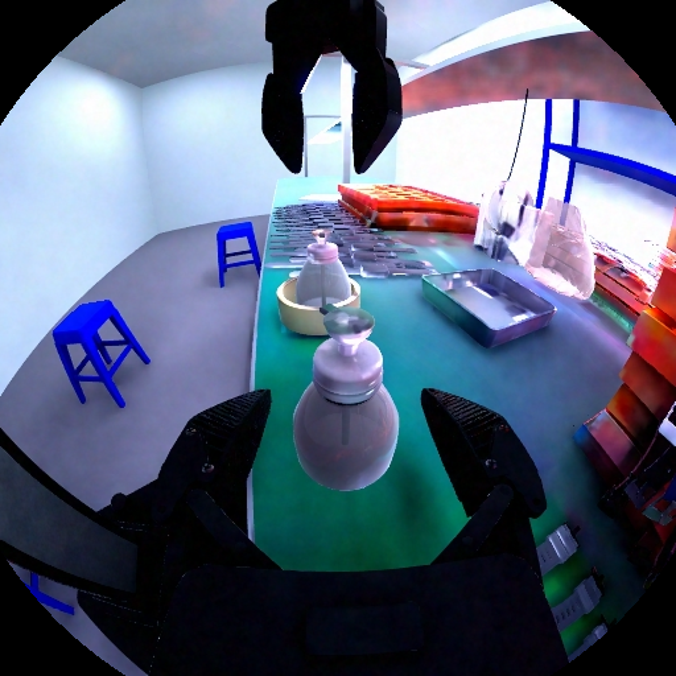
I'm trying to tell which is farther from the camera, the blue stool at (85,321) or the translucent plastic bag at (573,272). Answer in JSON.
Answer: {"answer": "blue stool"}
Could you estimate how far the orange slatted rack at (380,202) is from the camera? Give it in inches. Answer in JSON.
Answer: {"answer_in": 24.9}
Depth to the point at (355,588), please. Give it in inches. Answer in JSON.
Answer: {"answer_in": 1.5}
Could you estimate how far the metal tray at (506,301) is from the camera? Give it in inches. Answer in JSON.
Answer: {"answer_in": 14.2}
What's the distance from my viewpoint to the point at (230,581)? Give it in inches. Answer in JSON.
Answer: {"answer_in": 1.5}
